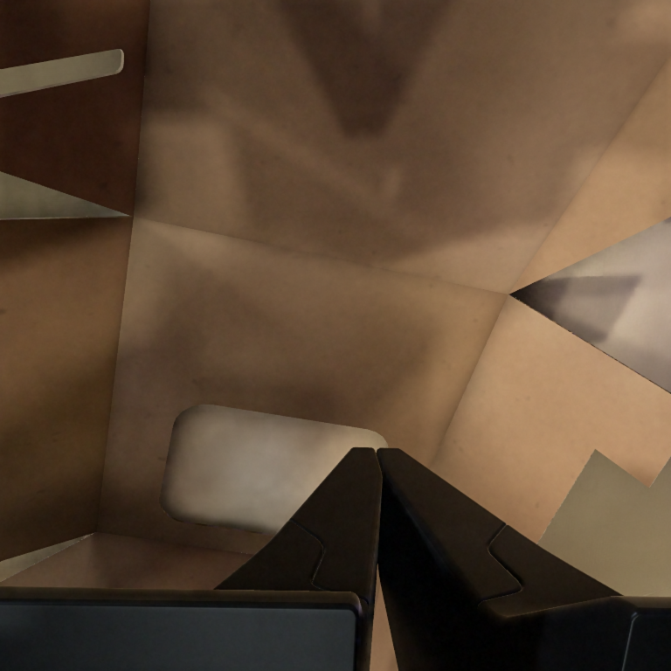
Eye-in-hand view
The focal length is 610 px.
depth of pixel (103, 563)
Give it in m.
0.204 meters
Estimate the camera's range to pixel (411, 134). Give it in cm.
13.2 centimeters
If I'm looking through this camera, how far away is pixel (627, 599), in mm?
35 millimeters
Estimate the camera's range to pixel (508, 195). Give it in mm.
146 millimeters
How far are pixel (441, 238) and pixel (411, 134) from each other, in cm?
3.1 centimeters
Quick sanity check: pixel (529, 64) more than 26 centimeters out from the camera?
No
